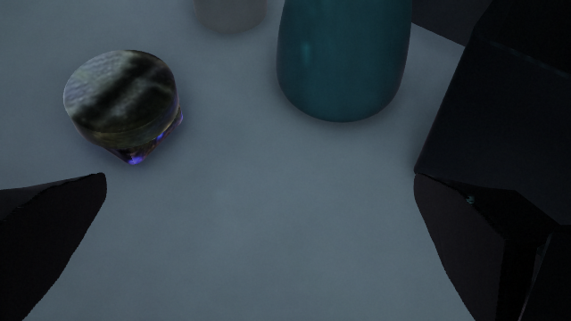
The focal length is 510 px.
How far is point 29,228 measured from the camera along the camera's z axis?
0.100 meters

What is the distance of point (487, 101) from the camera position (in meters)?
0.228

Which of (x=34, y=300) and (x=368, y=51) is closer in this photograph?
(x=34, y=300)

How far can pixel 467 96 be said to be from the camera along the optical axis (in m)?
0.233

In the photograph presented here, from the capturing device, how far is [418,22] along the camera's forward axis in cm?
34.7

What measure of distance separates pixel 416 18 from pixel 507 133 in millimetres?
140

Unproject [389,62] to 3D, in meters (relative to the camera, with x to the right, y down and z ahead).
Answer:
(0.059, -0.055, 0.287)

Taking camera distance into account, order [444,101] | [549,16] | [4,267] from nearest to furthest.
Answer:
1. [4,267]
2. [444,101]
3. [549,16]

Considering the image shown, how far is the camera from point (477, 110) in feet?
0.771

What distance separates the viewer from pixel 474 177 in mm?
269

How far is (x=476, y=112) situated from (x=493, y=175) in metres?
0.041

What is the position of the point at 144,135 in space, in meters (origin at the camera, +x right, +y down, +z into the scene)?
(-0.077, -0.014, 0.280)

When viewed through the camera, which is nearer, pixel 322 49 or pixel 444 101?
pixel 444 101

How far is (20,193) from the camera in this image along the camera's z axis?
0.106 m

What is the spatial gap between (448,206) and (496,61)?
121 millimetres

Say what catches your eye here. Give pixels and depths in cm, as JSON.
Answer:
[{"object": "small jar", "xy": [129, 88], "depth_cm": 28.5}]

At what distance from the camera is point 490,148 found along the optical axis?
24.7 cm

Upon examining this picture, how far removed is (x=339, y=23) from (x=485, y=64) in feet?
0.262
